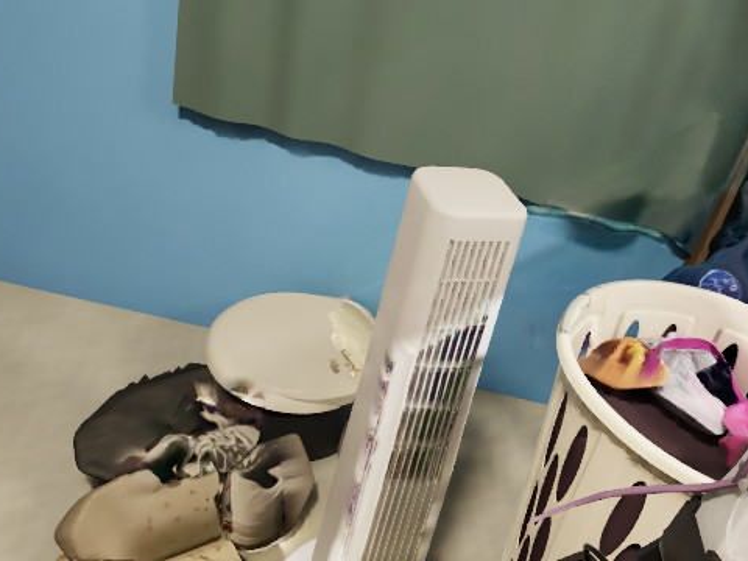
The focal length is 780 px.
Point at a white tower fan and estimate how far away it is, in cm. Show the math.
Pixel: (387, 424)
Opposite edges: (364, 358), (473, 394)
Size in pixels = √((473 − 364)² + (394 − 358)²) = 115 px
Real size ≈ 15.5 cm
Depth = focal length × real size / size in pixels = 780 × 15.5 / 115 = 105.1 cm
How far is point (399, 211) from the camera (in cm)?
157.9
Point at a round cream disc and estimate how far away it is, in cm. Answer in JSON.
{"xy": [246, 348], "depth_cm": 141.4}
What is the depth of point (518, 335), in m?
1.722
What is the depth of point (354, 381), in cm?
142.1
